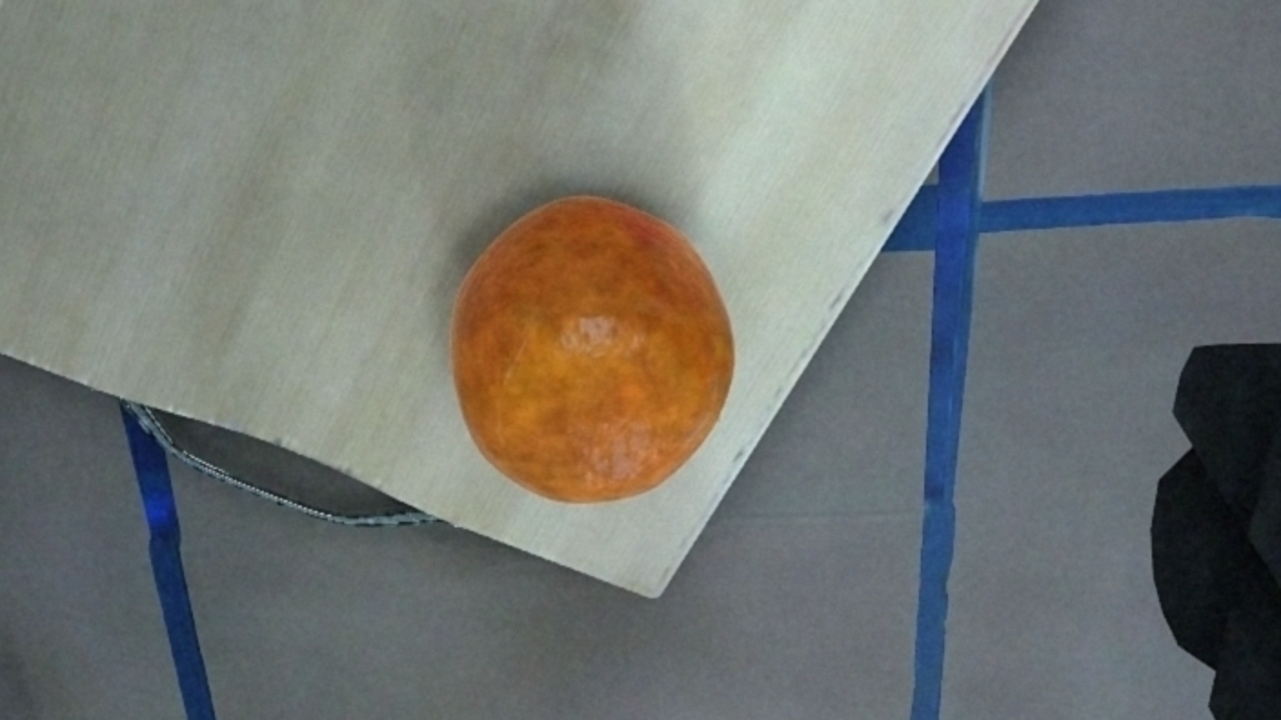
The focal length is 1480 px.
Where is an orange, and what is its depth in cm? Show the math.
Pixel: (588, 319)
Opposite edges: (484, 457), (694, 247)
Apparent size = √((694 − 484)² + (457 − 247)²) = 297 px
True size ≈ 7.3 cm
Distance from the camera = focal length × true size ÷ apparent size = 1480 × 7.3 ÷ 297 = 36.4 cm
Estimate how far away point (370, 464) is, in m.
0.431
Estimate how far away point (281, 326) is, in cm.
41.0
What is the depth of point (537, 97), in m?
0.382
